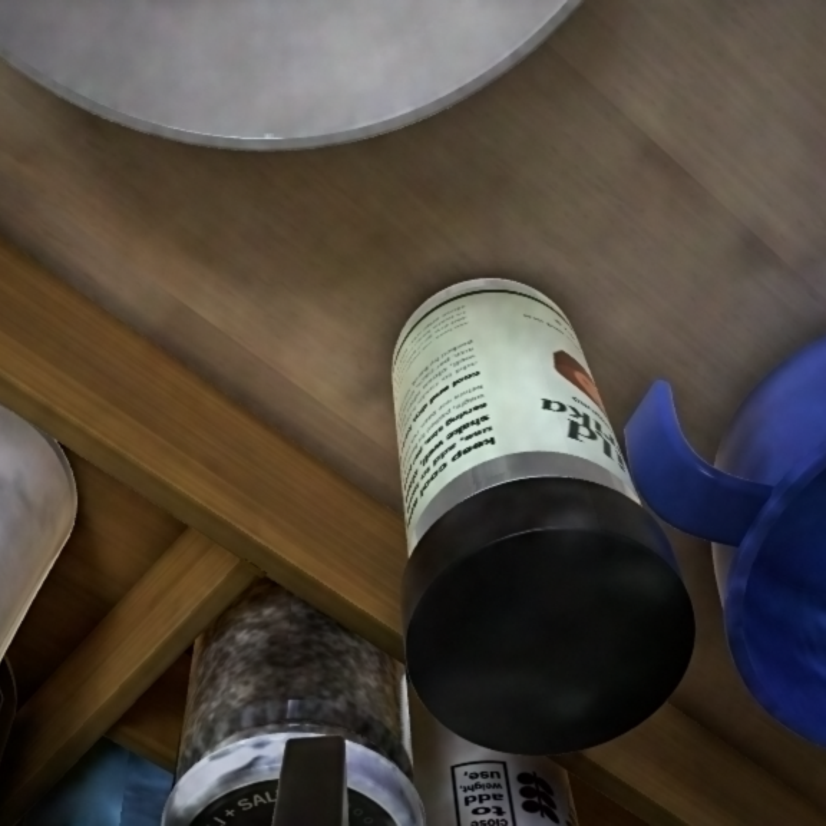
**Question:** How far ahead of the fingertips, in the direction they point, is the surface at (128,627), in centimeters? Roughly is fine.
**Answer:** 15 centimeters.

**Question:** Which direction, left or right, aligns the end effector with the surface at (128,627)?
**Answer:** Pretty sure it's left.

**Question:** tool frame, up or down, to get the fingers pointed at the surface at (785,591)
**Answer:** The gripper should go down.

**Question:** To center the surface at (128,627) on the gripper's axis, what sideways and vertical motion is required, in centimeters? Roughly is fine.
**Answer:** Move the gripper 9 centimeters left and 3 centimeters down.

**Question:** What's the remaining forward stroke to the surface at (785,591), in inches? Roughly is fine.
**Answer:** The surface at (785,591) is 7 inches ahead.

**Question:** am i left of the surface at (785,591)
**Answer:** Yes

